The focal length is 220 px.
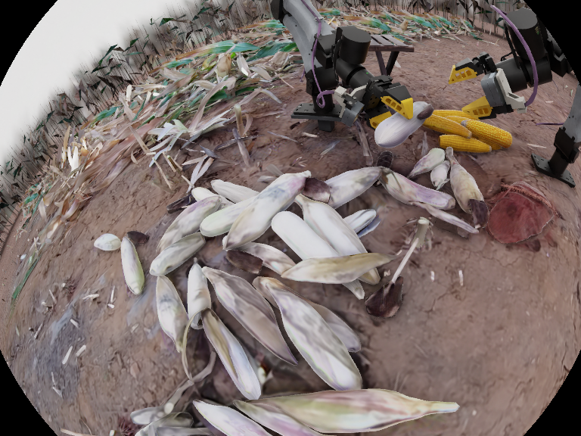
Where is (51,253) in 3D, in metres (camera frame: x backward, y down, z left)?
(-0.706, 0.206, 1.367)

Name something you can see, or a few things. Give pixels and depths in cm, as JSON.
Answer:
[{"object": "grey wooden stool", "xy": [384, 45], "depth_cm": 50.9}, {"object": "purple streaked corn ear", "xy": [425, 195], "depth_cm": 41.2}, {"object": "grey ear", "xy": [169, 322], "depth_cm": 33.1}, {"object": "unshucked corn ear", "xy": [377, 411], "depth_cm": 18.2}, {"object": "mottled ear", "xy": [307, 333], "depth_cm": 26.7}]

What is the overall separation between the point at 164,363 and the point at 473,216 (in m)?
0.688

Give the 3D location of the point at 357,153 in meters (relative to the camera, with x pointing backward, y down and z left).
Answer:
(-0.580, -0.182, -0.188)

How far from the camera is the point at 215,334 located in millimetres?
336

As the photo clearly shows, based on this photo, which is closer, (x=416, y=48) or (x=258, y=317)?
(x=258, y=317)

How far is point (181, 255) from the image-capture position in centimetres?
47.8

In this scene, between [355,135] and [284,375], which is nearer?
[284,375]

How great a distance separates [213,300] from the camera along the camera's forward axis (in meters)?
0.412

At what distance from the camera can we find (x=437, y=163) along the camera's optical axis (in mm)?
469

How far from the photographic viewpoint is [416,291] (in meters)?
0.342

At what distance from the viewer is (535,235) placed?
0.248m

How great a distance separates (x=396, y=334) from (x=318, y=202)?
0.279 m

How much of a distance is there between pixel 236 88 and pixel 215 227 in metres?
1.139

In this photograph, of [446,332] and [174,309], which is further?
[174,309]

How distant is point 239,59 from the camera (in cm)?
116.0

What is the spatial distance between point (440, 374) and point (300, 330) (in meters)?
0.246

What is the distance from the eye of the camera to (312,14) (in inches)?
14.40
